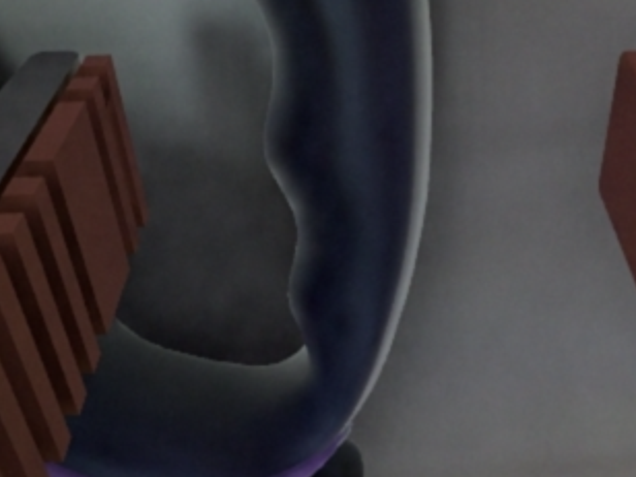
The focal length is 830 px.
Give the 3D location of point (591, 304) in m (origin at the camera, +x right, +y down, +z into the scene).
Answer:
(0.039, 0.009, 0.115)

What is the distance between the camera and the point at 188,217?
0.11m

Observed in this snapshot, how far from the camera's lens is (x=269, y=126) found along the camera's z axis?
0.09m

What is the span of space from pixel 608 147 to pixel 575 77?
0.115 ft

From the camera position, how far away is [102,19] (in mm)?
104

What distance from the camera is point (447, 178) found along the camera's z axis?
10.9 cm

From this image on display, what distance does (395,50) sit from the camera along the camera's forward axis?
77 mm

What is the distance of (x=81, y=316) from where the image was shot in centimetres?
6.1

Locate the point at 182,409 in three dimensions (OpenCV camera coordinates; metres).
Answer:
(-0.017, 0.021, 0.104)

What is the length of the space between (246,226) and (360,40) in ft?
0.14

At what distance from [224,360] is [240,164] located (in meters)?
0.03

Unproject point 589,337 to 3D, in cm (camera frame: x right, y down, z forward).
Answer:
(3.9, 1.4, 11.7)

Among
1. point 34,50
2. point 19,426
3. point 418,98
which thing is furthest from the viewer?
point 34,50

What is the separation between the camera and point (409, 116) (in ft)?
0.27

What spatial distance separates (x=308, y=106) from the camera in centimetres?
8.0

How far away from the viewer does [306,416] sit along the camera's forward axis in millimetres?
96

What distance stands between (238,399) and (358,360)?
2.4cm

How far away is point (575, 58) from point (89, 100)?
0.208 ft

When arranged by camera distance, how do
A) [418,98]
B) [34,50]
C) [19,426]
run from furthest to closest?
[34,50]
[418,98]
[19,426]

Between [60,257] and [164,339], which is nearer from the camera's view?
[60,257]

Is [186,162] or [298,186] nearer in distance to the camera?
[298,186]

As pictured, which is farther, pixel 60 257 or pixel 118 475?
pixel 118 475

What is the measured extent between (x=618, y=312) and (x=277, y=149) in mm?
60
